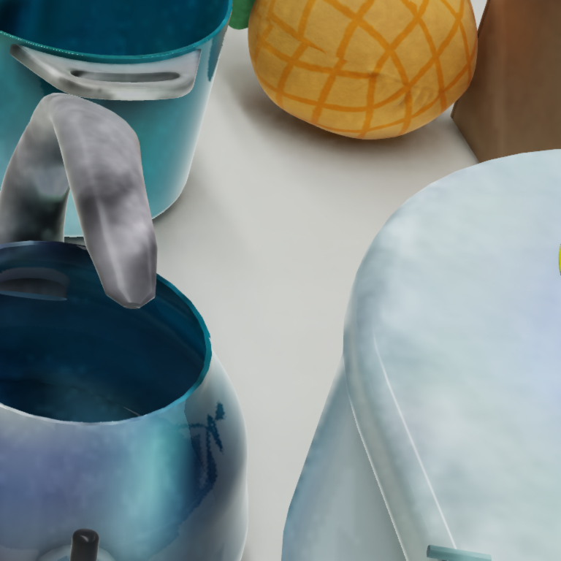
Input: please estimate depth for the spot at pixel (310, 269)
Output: about 585 millimetres
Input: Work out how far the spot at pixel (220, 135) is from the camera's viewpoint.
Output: about 644 millimetres
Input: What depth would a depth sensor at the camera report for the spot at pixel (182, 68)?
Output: about 518 millimetres
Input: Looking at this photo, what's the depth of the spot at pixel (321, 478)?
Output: about 240 millimetres
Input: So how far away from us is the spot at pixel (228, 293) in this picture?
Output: about 562 millimetres
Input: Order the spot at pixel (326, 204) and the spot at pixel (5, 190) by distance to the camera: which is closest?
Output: the spot at pixel (5, 190)
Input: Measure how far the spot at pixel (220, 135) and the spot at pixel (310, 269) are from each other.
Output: about 88 millimetres
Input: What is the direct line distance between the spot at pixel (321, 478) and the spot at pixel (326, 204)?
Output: about 387 millimetres
